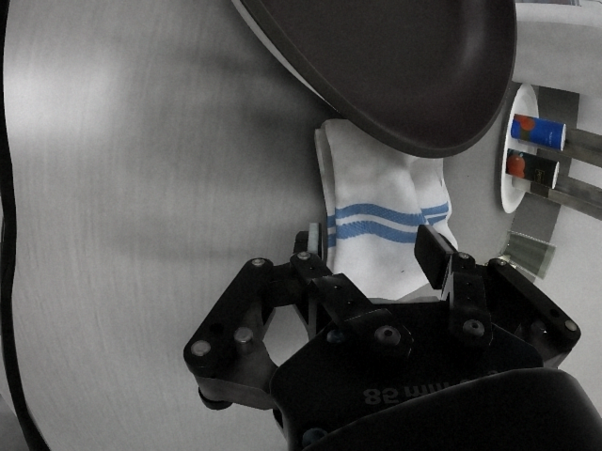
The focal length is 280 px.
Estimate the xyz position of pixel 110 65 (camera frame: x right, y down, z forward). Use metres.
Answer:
(-0.092, -0.078, 0.101)

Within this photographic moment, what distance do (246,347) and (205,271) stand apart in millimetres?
103

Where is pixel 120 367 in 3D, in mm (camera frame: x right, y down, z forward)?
(-127, 101, 155)

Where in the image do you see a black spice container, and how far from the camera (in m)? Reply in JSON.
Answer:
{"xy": [517, 160], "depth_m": 0.329}

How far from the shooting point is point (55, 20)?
7.4 centimetres

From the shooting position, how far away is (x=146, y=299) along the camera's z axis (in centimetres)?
15.3

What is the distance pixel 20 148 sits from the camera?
88mm

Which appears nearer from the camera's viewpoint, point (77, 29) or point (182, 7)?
point (77, 29)

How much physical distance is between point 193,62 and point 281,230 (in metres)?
0.118

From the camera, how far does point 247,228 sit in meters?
0.175

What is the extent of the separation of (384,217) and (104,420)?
0.921 ft

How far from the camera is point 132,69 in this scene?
4.24 inches

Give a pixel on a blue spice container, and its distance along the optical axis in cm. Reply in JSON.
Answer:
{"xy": [541, 134], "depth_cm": 29.7}

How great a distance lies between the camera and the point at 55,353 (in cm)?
12.5

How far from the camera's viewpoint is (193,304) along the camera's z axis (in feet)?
0.564

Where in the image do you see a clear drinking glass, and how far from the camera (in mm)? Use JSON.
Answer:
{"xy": [544, 252], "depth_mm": 380}

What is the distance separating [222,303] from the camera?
0.090 meters

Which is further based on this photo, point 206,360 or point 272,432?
point 272,432

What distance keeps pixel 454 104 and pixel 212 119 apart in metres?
0.203

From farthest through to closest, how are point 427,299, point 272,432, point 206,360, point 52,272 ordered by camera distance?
point 272,432
point 52,272
point 427,299
point 206,360
